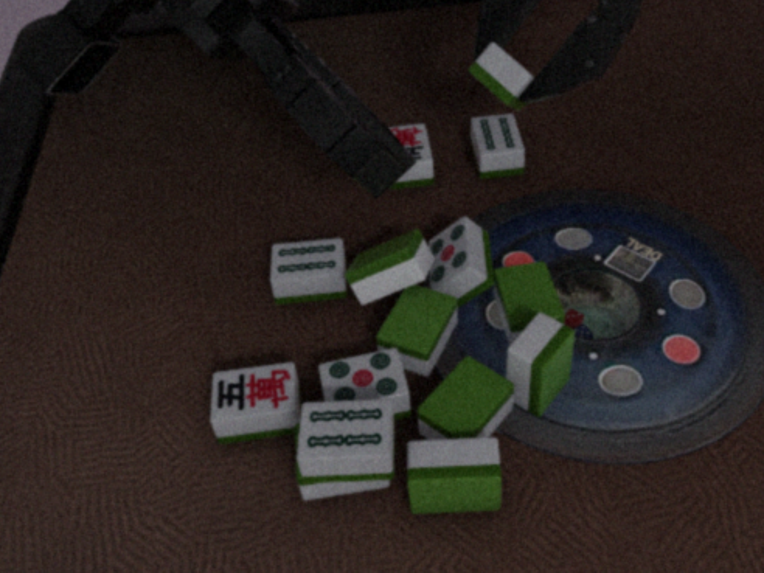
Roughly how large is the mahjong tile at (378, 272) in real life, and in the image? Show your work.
True span ≈ 5.9 cm
Opposite edges: (349, 285), (429, 250)
Span in pixels = √((429 − 349)² + (285 − 250)²) = 87 px
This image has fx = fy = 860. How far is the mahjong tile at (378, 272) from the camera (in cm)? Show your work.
Distance = focal length × true span ÷ span in pixels = 860 × 5.9 ÷ 87 = 58.3 cm
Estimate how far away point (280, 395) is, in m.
0.504
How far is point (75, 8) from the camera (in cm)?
52.4
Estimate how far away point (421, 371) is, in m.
0.537
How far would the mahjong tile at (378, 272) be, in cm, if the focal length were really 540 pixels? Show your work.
Distance = focal length × true span ÷ span in pixels = 540 × 5.9 ÷ 87 = 36.6 cm
